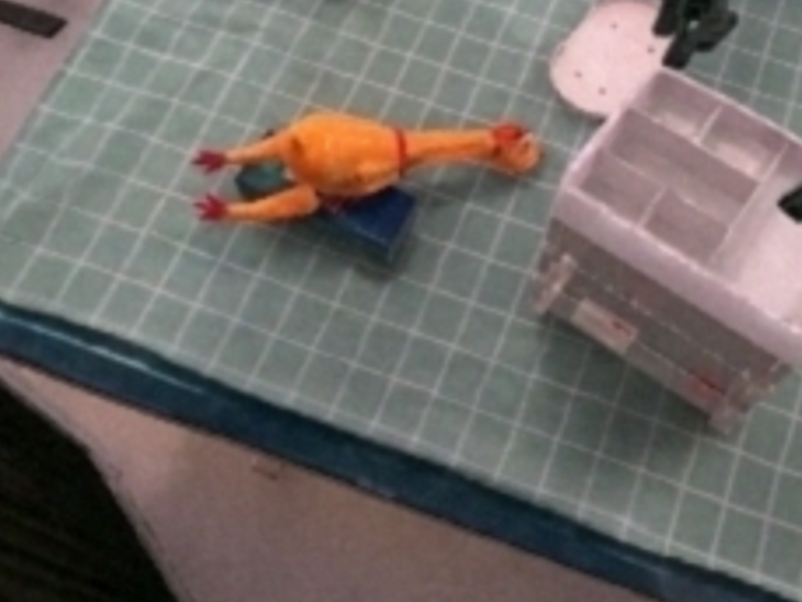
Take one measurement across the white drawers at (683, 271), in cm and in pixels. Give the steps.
Physical span ≈ 24.4 cm
Edges: (626, 360), (779, 126)
Span in pixels = √((779 - 626)² + (360 - 126)²) = 280 px
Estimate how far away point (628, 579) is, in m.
0.84
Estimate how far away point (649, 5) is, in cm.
108.0
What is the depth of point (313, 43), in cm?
104.3
